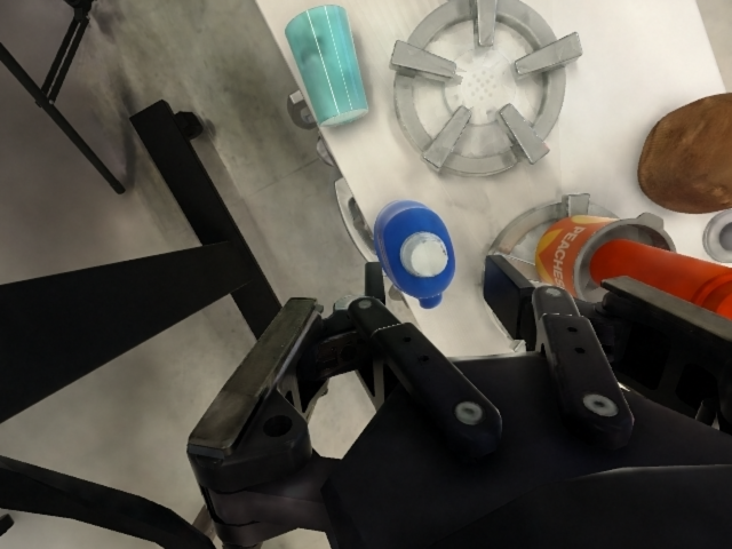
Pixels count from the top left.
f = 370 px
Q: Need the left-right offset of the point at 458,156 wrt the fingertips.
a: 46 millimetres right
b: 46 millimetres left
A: a
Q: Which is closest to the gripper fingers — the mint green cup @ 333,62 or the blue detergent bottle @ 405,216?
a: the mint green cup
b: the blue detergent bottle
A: b
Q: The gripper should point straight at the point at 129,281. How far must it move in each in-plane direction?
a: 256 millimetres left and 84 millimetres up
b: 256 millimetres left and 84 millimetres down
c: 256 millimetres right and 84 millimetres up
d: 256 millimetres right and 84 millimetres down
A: b
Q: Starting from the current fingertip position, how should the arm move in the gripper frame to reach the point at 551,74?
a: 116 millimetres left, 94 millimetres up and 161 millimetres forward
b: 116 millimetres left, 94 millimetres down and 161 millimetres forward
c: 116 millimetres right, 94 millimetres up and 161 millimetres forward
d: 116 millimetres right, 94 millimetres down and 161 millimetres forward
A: c
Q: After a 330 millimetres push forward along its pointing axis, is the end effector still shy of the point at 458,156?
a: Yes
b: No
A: b
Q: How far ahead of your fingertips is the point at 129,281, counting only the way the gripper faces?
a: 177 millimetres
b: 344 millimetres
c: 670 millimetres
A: a
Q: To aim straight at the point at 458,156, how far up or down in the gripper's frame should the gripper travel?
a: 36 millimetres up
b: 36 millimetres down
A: a
